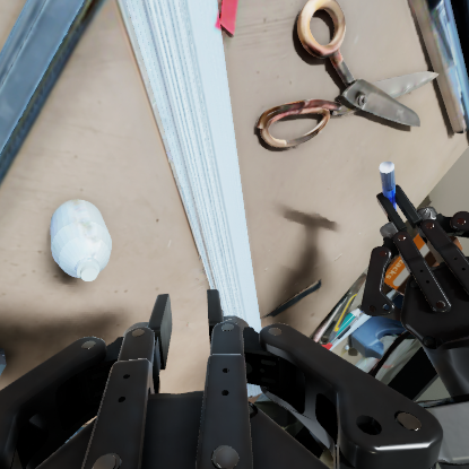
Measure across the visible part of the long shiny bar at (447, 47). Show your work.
True size ≈ 3.1 cm
Edges: (428, 53), (459, 44)
Size in pixels = sqrt((459 - 428)^2 + (53 - 44)^2) = 32 px
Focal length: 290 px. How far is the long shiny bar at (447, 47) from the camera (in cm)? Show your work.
Distance = focal length * true size / size in pixels = 290 * 3.1 / 32 = 28.1 cm
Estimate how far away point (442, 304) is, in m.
0.216
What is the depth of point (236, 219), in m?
0.284
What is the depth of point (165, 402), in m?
0.086
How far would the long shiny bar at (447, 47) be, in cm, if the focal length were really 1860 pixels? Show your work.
Distance = focal length * true size / size in pixels = 1860 * 3.1 / 32 = 180.2 cm
